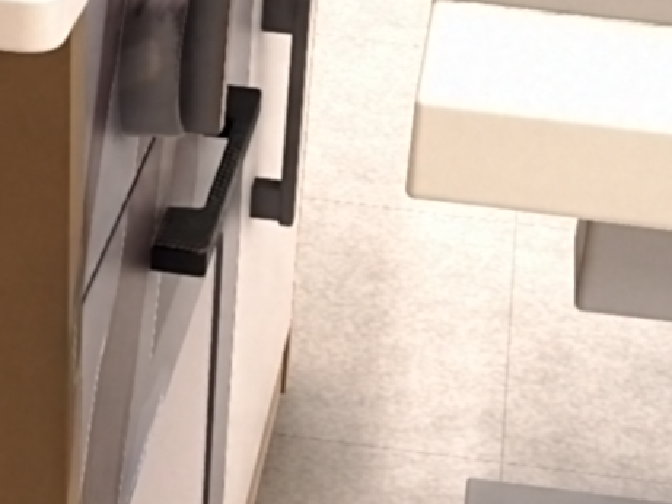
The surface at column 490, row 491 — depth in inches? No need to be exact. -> 43 inches
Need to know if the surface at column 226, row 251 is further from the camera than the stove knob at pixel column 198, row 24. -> yes
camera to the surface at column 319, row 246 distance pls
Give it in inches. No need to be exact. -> 54 inches
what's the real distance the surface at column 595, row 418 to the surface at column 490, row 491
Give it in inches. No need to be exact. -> 6 inches
